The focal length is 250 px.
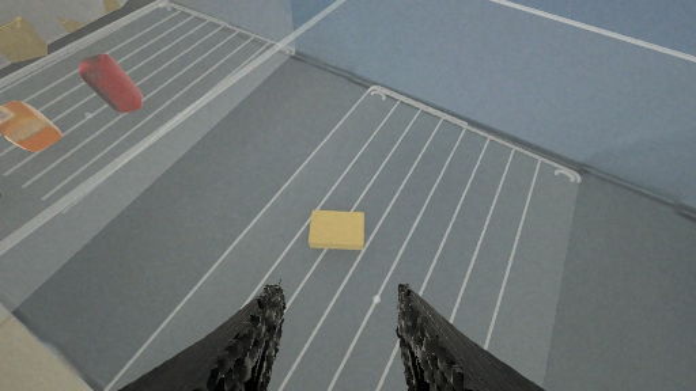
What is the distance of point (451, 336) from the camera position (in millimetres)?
61

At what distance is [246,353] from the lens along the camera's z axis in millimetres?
62

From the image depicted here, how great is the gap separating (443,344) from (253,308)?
52 millimetres

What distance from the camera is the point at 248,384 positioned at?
7.4cm

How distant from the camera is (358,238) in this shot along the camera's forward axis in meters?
0.147

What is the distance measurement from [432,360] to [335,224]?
3.82 inches

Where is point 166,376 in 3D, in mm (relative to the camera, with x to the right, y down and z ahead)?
(-33, 33, 46)

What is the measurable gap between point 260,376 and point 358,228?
0.089 meters

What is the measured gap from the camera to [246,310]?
0.239 ft

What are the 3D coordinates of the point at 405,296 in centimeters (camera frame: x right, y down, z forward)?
(1.9, 3.4, 8.5)

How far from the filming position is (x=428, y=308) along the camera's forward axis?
0.247 ft

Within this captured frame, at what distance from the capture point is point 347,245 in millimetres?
146

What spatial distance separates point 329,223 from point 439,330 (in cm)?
9.5

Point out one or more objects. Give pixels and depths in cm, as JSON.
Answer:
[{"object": "tan rectangular block", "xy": [321, 227], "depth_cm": 14.9}]

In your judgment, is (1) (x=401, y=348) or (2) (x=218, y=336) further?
(1) (x=401, y=348)

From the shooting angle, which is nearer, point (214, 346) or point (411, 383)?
point (214, 346)

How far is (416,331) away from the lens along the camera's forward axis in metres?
0.072
